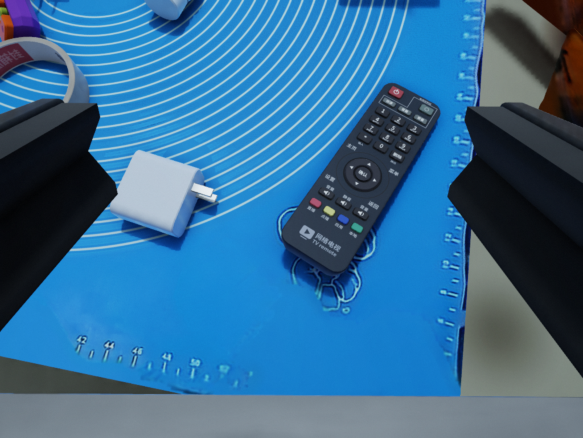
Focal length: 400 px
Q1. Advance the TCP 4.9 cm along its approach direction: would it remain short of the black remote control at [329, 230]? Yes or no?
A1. yes

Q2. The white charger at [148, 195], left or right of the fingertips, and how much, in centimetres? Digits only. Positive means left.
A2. 9.3

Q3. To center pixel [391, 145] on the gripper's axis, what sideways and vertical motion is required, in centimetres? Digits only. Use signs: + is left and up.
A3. (-7.3, -6.3)

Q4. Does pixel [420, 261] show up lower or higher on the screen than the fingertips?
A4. lower

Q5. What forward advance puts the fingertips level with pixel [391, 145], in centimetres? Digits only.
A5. 17.1

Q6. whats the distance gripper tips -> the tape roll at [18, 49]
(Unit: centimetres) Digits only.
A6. 31.3

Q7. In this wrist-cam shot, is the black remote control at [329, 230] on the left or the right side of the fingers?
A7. right

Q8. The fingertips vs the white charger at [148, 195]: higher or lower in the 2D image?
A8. higher

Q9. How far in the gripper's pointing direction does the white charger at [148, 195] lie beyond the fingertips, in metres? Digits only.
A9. 0.136

